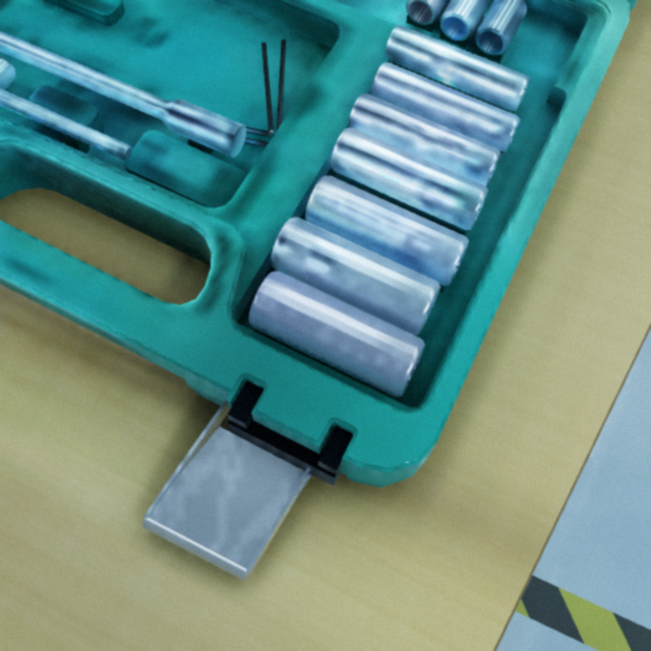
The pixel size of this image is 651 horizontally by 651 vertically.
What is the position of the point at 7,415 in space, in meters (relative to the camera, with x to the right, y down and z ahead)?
(-0.097, 0.027, 0.232)

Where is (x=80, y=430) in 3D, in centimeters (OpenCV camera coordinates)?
(-7.4, 3.2, 23.0)

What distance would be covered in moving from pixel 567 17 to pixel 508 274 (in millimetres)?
114

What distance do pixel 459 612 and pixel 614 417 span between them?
0.871 metres

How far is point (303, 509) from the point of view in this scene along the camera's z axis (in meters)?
0.221

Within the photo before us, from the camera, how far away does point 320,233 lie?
0.222 meters

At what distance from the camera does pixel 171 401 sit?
23.4cm

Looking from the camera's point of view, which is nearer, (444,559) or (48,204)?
(444,559)

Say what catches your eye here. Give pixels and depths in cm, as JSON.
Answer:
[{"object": "deep socket", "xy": [353, 353], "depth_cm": 20.8}, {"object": "extension bar", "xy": [190, 127], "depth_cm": 24.4}, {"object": "hex key", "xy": [284, 51], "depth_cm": 27.6}]

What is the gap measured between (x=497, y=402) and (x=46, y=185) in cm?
16.8

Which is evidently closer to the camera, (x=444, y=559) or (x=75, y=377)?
(x=444, y=559)

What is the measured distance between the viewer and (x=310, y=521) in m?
0.219

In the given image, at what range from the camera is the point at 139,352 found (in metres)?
0.219

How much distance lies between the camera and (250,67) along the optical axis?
0.274 meters

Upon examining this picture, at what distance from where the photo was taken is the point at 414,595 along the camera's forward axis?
0.211 metres

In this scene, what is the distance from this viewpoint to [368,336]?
208mm

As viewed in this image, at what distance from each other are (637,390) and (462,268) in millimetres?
879

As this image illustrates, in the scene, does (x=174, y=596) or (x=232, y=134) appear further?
(x=232, y=134)
